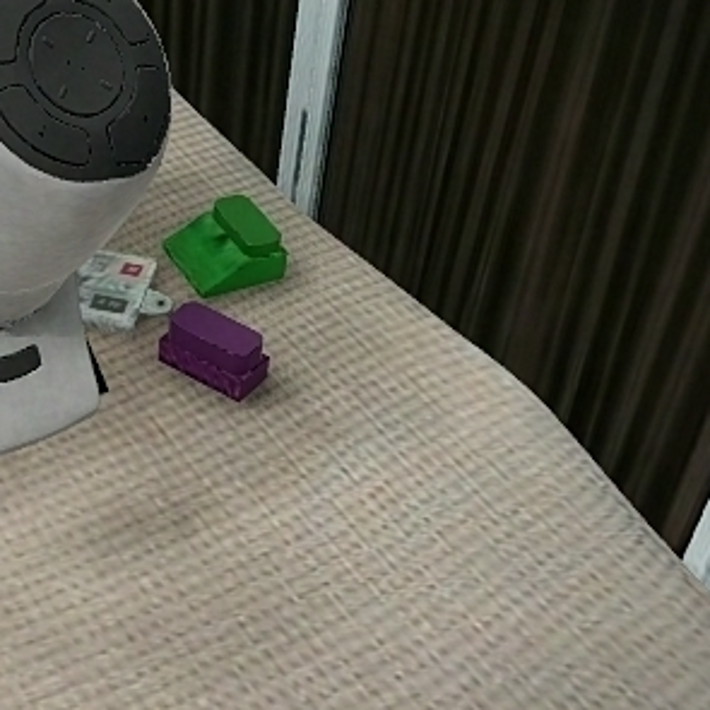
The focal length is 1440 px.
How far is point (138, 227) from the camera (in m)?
1.039
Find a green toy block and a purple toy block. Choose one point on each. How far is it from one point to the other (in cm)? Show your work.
Green toy block: pixel (249, 251), depth ≈ 97.7 cm
Purple toy block: pixel (198, 340), depth ≈ 89.8 cm
Offset across the image ≈ 7.2 cm
Depth offset = 97.7 − 89.8 = 7.9 cm
Straight-line distance = √(offset across the image² + depth offset²) = √(7.2² + 7.9²) = 10.7 cm
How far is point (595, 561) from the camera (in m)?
0.822
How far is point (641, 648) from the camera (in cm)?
77.7
